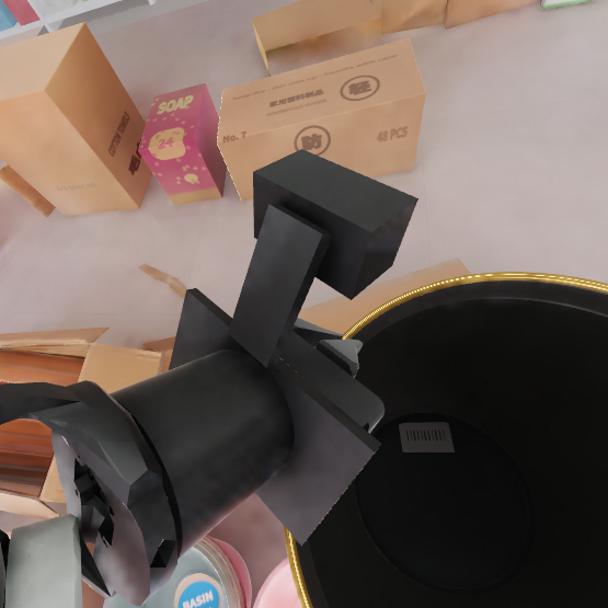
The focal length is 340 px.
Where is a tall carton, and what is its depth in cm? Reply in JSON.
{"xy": [62, 132], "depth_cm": 117.7}
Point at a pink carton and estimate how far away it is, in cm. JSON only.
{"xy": [184, 124], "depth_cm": 119.7}
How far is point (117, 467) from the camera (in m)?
0.079
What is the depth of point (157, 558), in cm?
9.0
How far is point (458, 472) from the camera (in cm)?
38.7
